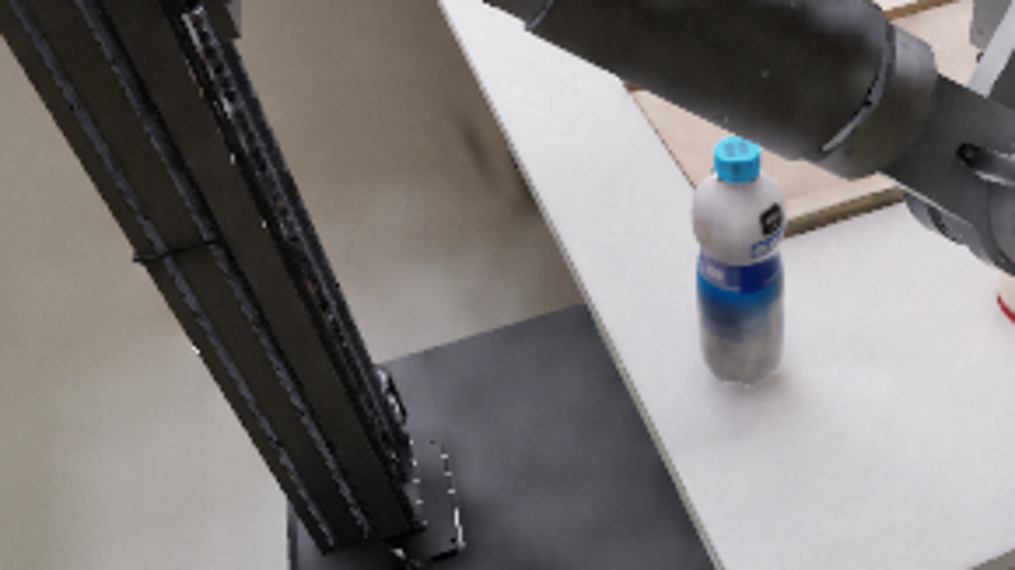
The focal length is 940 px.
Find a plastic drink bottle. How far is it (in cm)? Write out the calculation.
Pixel: (743, 330)
Edge pixels: (696, 276), (784, 276)
Apparent span = 784 − 696 = 88 px
Real span ≈ 5.9 cm
Distance from the camera = focal length × real span / apparent span = 940 × 5.9 / 88 = 63.0 cm
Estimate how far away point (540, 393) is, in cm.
125.2
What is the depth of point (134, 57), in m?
0.64
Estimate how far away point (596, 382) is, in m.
1.25
